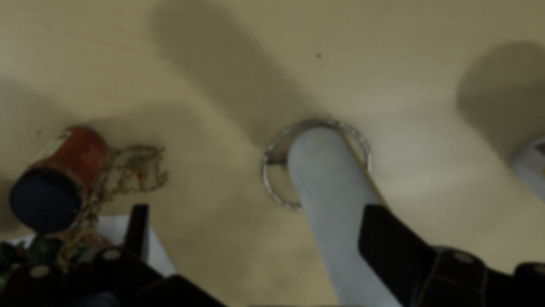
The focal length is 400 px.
Going straight from pixel 149,18 to the jar located at 93,151 covers 17 centimeters.
The z-distance from the camera to the jar located at 93,151 is 44 centimeters.
Judging by eye, pixel 496,246 is 62 centimeters from the camera.
Taking depth into account, pixel 268,237 and pixel 533,182 are 31 centimeters apart.
Pixel 268,237 is more remote from the camera than pixel 323,189 by 18 centimeters.
In this image, the depth of pixel 533,182 is roughly 52 centimeters.
The segment joining pixel 206,69 and pixel 323,189 has a length of 19 centimeters.
